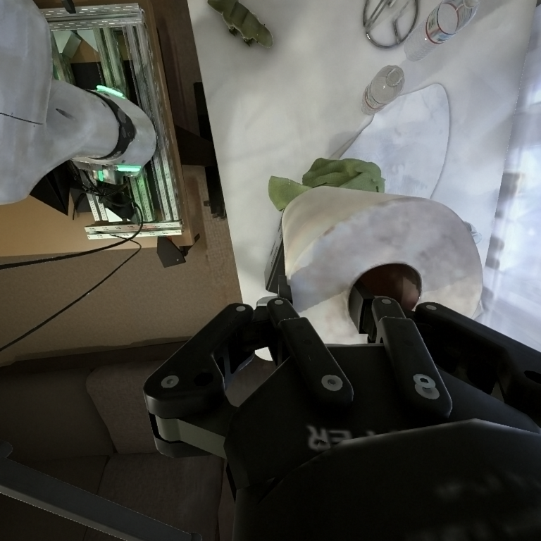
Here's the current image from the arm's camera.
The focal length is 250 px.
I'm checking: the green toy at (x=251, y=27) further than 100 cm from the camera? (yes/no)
No
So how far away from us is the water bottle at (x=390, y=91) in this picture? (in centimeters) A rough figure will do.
49 cm
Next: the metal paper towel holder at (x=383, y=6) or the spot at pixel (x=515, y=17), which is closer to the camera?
The metal paper towel holder at (x=383, y=6)
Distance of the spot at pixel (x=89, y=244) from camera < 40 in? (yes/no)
Yes
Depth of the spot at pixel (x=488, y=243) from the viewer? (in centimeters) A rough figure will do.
78 cm
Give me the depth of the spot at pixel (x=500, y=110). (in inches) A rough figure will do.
26 in
